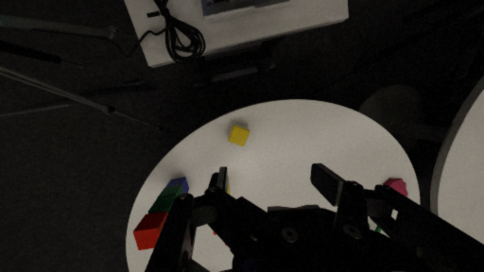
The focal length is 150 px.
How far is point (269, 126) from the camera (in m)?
0.486
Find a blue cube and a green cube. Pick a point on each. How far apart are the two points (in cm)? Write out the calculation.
Blue cube: at (176, 180), depth ≈ 47.3 cm
Green cube: at (175, 188), depth ≈ 42.3 cm
Gap in the image plane ≈ 2.0 cm
Depth gap = 47.3 − 42.3 = 5.0 cm
Straight-line distance = √(gap in the image plane² + depth gap²) = √(2.0² + 5.0²) = 5.4 cm
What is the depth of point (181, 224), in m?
0.076
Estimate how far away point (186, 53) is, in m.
0.425
